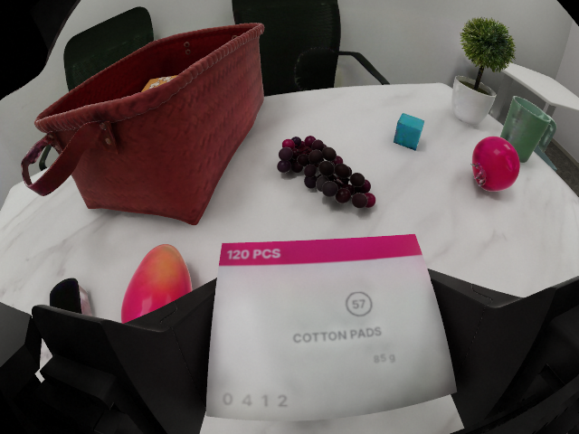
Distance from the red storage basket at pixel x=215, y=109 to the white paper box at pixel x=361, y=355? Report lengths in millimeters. 306
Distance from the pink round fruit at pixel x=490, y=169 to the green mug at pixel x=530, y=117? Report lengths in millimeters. 182
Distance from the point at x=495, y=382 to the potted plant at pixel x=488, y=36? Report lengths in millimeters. 546
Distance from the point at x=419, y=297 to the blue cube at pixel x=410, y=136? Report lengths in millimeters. 358
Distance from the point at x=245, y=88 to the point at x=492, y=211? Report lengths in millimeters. 417
